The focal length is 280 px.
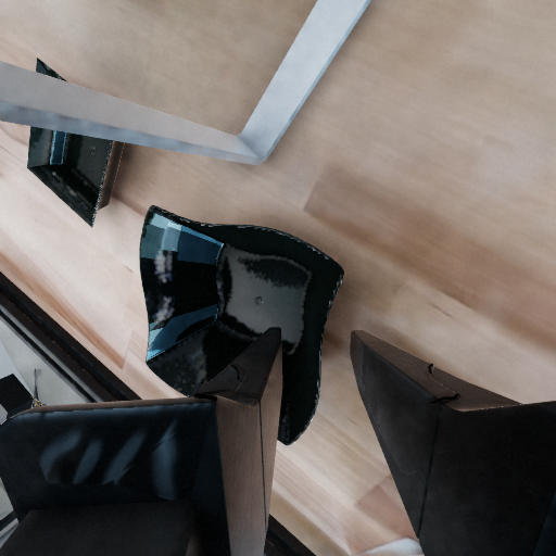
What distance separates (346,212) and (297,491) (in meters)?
0.17

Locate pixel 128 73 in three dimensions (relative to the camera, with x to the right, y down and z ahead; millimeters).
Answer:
(-76, -104, 143)

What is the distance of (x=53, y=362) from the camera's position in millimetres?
226

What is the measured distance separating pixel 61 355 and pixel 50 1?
225 mm

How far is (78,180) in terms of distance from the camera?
174mm

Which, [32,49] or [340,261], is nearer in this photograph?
[340,261]

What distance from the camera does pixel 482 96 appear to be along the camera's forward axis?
0.09m

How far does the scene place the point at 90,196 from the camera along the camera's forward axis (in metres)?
0.17

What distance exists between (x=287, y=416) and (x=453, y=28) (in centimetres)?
15.4

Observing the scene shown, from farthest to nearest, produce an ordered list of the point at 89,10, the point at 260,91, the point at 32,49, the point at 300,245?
1. the point at 32,49
2. the point at 89,10
3. the point at 260,91
4. the point at 300,245

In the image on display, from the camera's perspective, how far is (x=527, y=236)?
0.09 m

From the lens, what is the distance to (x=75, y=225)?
7.68 inches

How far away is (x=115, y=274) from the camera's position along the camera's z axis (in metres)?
0.19

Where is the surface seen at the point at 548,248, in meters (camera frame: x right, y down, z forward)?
(0.090, -0.010, 0.093)

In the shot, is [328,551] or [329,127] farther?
[328,551]

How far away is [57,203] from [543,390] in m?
0.29

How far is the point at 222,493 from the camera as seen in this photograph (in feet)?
0.12
